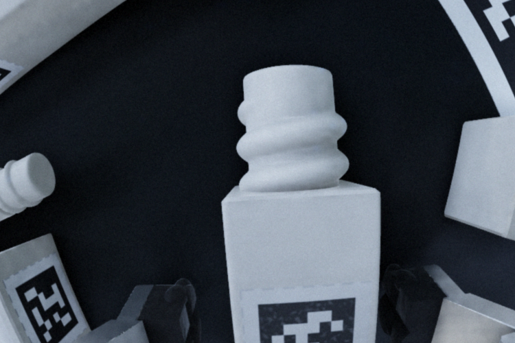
Q1. Relative to my fingertips, how far to the side is the surface at (378, 135), in millimeters?
A1. Centering the tool tip on the surface at (378, 135) calls for a sideways translation of 25 mm right.

Q2. The surface at (378, 135): does the gripper go up or down in its camera picture to point straight at it?
A2. Per the wrist feed, pointing the jaws at the surface at (378, 135) needs a move up.

Q3. How far must the arm move sideways so the gripper is aligned with the surface at (58, 185), in millimeters?
A3. Centering the tool tip on the surface at (58, 185) calls for a sideways translation of 70 mm left.

